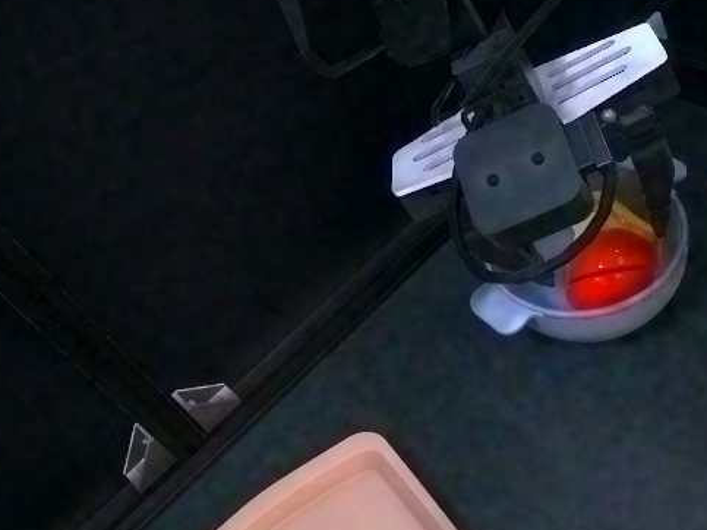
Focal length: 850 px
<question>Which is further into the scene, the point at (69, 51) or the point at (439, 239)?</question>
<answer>the point at (439, 239)</answer>
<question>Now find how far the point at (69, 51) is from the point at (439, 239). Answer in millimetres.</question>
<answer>272 mm</answer>
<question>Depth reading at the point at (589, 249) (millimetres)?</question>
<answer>464 mm</answer>
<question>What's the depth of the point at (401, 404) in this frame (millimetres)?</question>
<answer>517 mm</answer>
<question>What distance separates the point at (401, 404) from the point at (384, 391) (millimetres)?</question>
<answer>16 mm</answer>
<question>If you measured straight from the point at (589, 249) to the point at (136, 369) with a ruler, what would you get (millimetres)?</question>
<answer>253 mm</answer>
